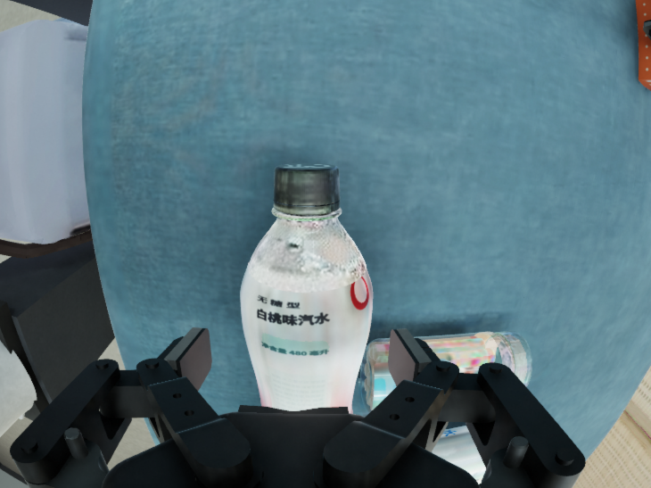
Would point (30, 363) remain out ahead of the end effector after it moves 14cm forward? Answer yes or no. no
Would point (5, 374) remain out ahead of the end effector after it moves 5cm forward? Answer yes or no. no
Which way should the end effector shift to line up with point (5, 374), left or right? For point (5, 374), it's left.
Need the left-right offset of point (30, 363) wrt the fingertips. I'd say 29.5cm left.
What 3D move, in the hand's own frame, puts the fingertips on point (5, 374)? It's 29.5cm left, 9.1cm down and 3.9cm forward.
